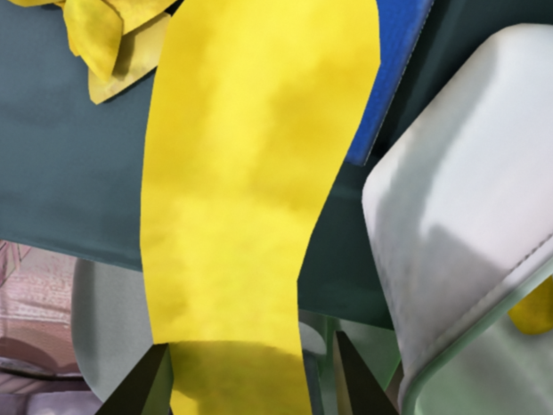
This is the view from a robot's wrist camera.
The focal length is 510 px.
need distance the point at column 10, row 223 to the point at column 316, row 107
Measure in centimetres. A rough figure will do. Digits only. 25
How far is the point at column 10, row 223 from me, looking through this camera, in centimetres? A rough figure will do. Digits only. 27
Depth estimate for the point at column 501, row 366, please. Measure in centimetres. A rough figure will do. Digits only. 22
What depth would a depth sensor at the camera report for the point at column 263, row 174, in centimetres? A rough figure will do. Digits only. 7
